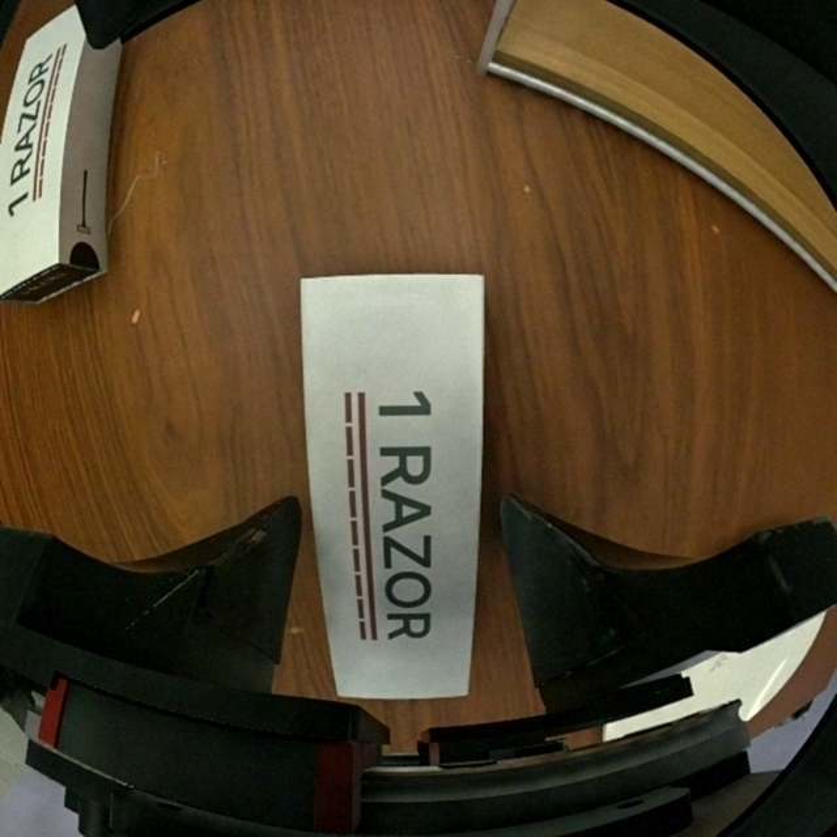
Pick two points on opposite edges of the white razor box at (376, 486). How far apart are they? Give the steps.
True size ≈ 5.5 cm
Endpoints: (310, 486), (480, 486)
Apparent size = 480 - 310 = 170 px
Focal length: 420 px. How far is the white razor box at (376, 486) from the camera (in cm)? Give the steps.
Distance = focal length · true size / apparent size = 420 · 5.5 / 170 = 13.6 cm
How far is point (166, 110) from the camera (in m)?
0.132
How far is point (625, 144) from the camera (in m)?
0.142
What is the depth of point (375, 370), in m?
0.125
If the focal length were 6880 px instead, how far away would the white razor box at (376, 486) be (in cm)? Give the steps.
Distance = focal length · true size / apparent size = 6880 · 5.5 / 170 = 222.6 cm
